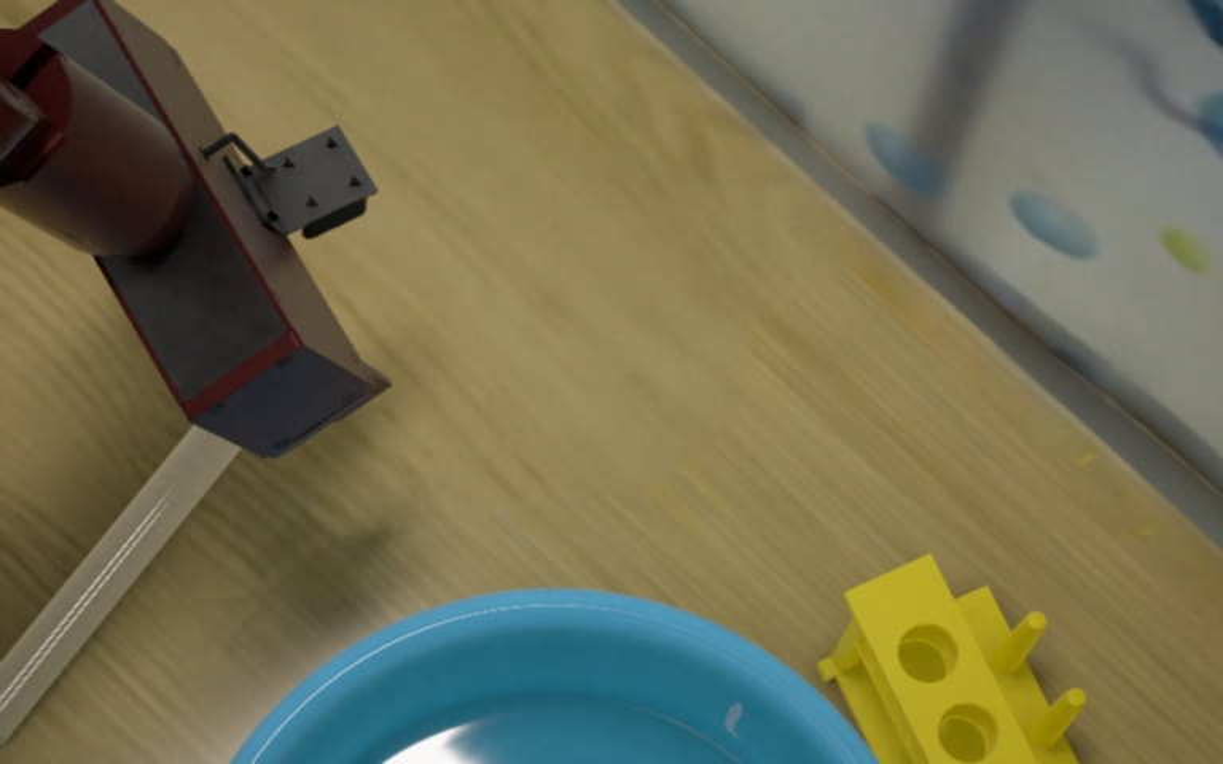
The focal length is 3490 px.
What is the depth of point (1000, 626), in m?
1.330
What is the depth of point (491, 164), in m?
1.379
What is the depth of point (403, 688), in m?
1.250
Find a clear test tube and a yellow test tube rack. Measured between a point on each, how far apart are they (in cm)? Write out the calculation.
Clear test tube: pixel (31, 683), depth ≈ 128.9 cm
Yellow test tube rack: pixel (913, 637), depth ≈ 127.3 cm
Difference across the image ≈ 32.5 cm
Depth difference = 128.9 − 127.3 = 1.6 cm
Distance = √(difference across the image² + depth difference²) = √(32.5² + 1.6²) = 32.5 cm
